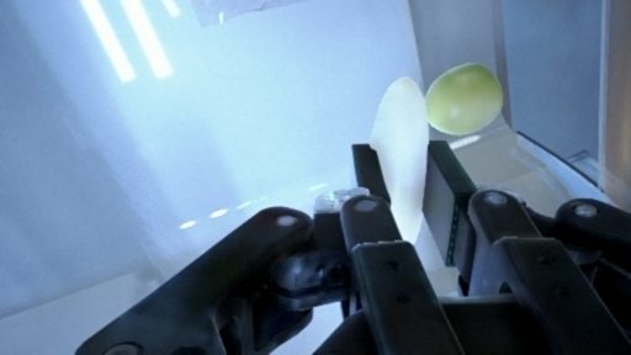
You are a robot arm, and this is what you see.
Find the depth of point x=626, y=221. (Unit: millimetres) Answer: It's about 119 mm away.
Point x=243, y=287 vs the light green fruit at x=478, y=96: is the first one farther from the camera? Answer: No.
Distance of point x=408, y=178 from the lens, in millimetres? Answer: About 162 mm.
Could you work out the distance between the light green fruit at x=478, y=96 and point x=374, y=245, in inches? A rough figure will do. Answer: Just about 9 in.
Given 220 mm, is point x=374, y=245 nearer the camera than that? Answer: Yes.
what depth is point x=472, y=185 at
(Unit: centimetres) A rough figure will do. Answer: It's about 14 cm away.
